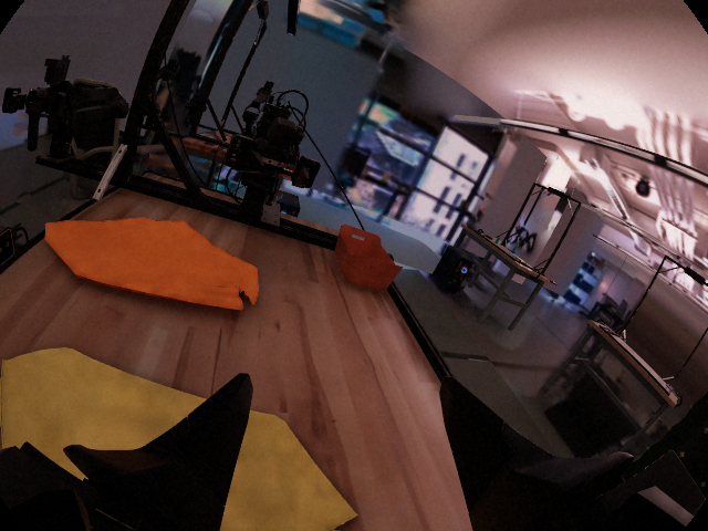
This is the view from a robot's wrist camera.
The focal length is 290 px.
* **range the orange-red basket located at (352, 260) to the orange towel located at (127, 245):** 0.442 m.
* **range the point at (100, 303) to the point at (372, 524):** 0.404 m.
* **range the point at (386, 352) to the point at (204, 309):** 0.300 m.
* **range the point at (45, 298) to the point at (232, 232):** 0.434 m.
* **camera range to the orange-red basket located at (352, 260):** 0.618 m.
* **the orange towel located at (127, 245) camera range:** 0.383 m.
